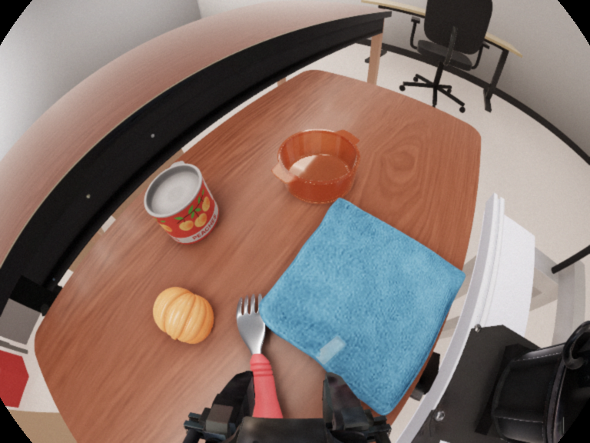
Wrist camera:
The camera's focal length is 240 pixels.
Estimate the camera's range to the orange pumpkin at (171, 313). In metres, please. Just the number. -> 0.165
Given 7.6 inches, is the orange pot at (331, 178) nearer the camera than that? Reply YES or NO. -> NO
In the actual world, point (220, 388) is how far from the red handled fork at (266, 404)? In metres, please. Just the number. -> 0.045
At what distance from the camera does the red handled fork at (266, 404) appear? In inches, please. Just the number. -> 5.5
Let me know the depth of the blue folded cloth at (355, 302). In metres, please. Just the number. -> 0.182
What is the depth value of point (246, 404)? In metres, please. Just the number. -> 0.097
